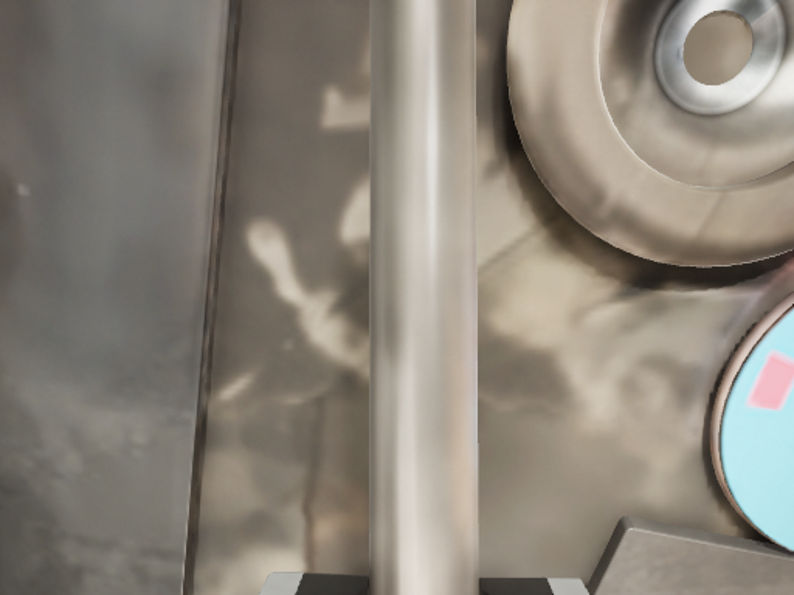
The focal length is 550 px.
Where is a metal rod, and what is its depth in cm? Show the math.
Location: (419, 530)
Endpoints: (369, 297), (477, 297)
Size in the image = 477 - 369 = 108 px
Physical size ~ 1.3 cm
Depth = focal length * physical size / size in the image = 550 * 1.3 / 108 = 6.6 cm
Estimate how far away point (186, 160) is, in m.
0.118
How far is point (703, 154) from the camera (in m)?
0.115
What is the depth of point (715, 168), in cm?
11.5
